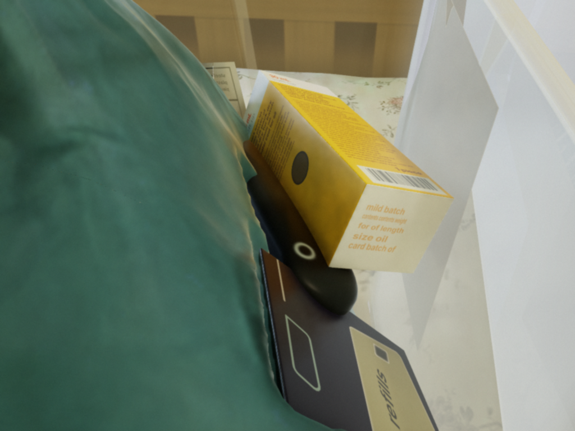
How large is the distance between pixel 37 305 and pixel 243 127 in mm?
195

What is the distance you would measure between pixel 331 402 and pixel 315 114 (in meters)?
0.150

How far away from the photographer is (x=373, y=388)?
198 millimetres

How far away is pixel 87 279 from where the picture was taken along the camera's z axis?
143 mm

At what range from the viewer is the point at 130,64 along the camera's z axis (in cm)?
19.3

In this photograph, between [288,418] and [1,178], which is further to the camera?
[1,178]

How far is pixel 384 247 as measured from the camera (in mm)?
233

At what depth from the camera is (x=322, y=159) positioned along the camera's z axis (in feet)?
0.792

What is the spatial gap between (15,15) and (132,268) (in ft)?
0.289

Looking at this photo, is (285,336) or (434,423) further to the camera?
(434,423)

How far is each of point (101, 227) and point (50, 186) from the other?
2.1 cm

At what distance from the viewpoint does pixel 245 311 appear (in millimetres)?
151

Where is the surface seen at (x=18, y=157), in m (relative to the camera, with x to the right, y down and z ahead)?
(-0.080, -0.017, 0.162)

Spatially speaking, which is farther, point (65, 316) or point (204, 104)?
point (204, 104)

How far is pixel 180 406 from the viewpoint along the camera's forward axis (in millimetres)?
126

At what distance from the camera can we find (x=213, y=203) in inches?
7.46

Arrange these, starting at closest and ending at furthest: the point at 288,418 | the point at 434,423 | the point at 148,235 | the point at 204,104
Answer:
the point at 288,418 < the point at 148,235 < the point at 434,423 < the point at 204,104

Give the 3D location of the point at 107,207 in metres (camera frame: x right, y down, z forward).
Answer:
(-0.052, -0.002, 0.156)

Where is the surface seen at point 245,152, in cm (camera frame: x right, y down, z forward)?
(-2.3, -3.4, 29.0)

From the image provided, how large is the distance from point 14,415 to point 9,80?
0.100 metres

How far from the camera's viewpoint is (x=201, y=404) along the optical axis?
0.126m

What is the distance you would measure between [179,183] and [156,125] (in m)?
0.026

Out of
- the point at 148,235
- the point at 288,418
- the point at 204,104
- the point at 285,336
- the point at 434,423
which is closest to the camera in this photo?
the point at 288,418
